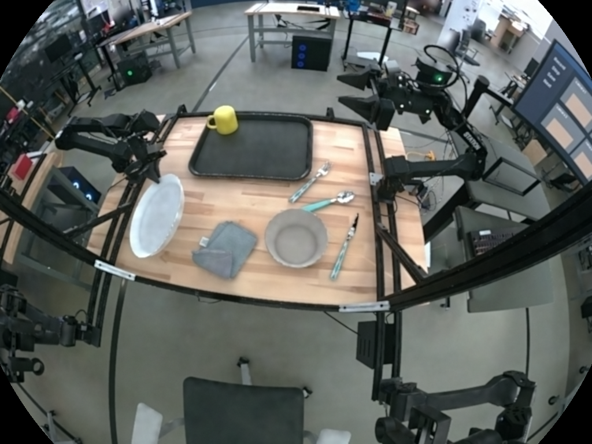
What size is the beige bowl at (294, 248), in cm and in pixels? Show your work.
Actual span ≈ 16.9 cm
Edges: (264, 237), (328, 237)
Span in the image = 328 − 264 = 64 px
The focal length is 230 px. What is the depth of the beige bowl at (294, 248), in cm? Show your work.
Distance = focal length × actual span / span in the image = 230 × 16.9 / 64 = 60.7 cm
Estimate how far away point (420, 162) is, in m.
0.569
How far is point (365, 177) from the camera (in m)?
0.772
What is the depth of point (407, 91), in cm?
35.2
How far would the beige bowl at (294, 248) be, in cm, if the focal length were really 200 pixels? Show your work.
Distance = focal length × actual span / span in the image = 200 × 16.9 / 64 = 52.8 cm
